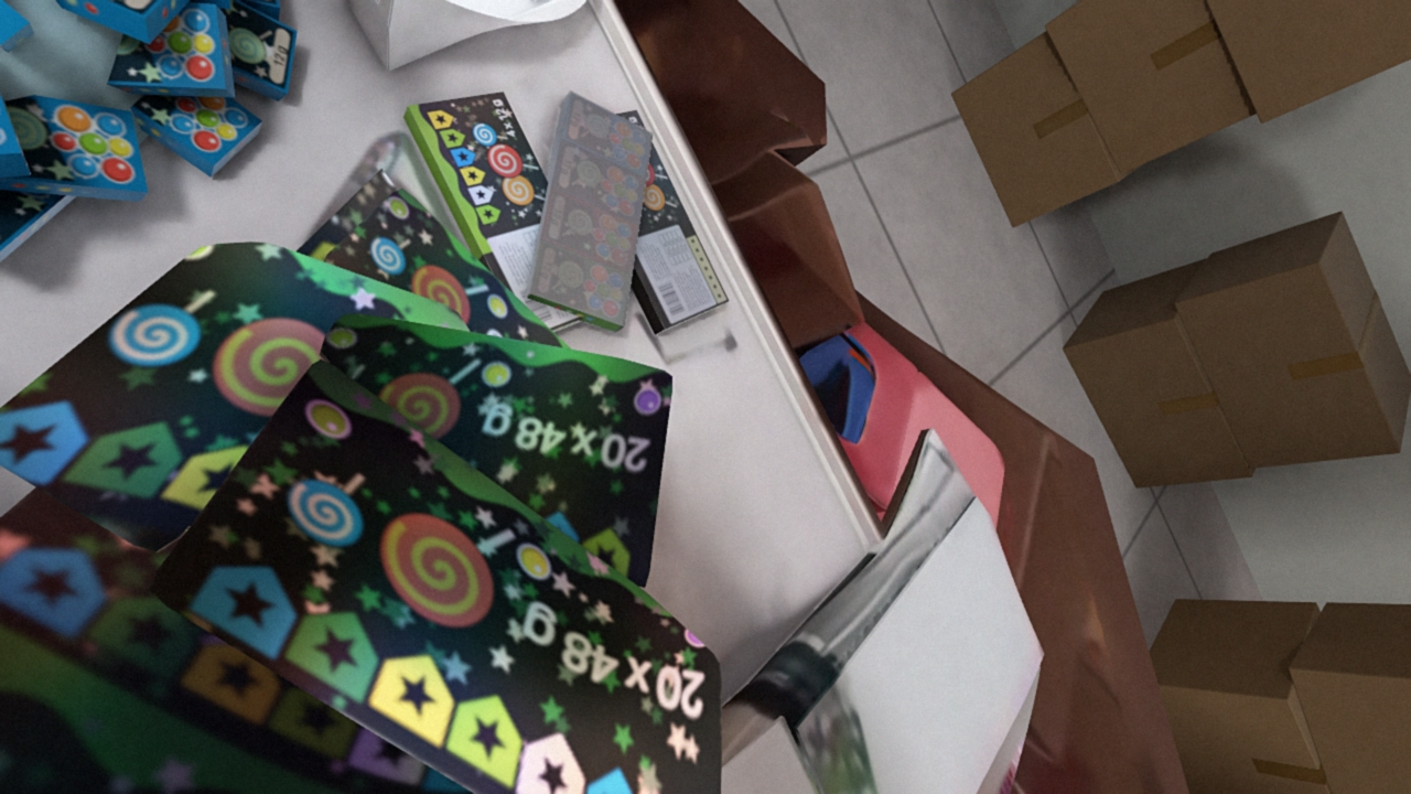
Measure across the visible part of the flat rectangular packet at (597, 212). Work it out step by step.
Real size ≈ 8.3 cm
Opposite edges: (544, 203), (640, 220)
Size in pixels = √((640 − 544)² + (220 − 203)²) = 97 px
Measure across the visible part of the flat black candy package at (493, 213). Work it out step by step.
Real size ≈ 8.0 cm
Opposite edges: (460, 230), (547, 187)
Size in pixels = √((547 − 460)² + (230 − 187)²) = 97 px
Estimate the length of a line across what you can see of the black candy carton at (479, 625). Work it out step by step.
Real size ≈ 11.4 cm
Opposite edges: (393, 744), (552, 525)
Size in pixels = √((552 − 393)² + (744 − 525)²) = 271 px
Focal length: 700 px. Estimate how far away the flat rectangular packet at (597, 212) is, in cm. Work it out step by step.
Depth = focal length × real size ÷ size in pixels = 700 × 8.3 ÷ 97 = 59.9 cm
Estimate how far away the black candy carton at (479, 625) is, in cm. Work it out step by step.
Depth = focal length × real size ÷ size in pixels = 700 × 11.4 ÷ 271 = 29.4 cm
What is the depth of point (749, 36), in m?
1.111
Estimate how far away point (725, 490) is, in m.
0.615
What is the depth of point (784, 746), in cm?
50.7
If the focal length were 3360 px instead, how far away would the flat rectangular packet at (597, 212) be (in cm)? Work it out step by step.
Depth = focal length × real size ÷ size in pixels = 3360 × 8.3 ÷ 97 = 287.5 cm
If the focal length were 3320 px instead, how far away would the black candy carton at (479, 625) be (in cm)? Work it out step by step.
Depth = focal length × real size ÷ size in pixels = 3320 × 11.4 ÷ 271 = 139.7 cm
